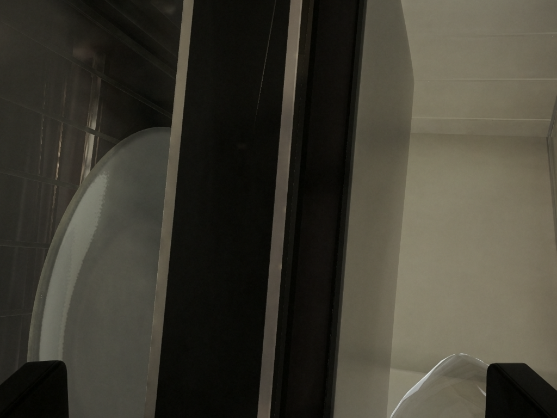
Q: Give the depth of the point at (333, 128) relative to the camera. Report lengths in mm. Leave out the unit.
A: 155
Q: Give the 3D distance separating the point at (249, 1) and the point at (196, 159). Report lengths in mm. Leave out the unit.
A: 28
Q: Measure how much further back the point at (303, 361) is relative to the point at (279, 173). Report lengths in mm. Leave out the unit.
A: 58
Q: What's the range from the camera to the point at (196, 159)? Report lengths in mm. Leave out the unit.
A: 94
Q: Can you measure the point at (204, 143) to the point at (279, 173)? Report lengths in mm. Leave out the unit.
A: 14
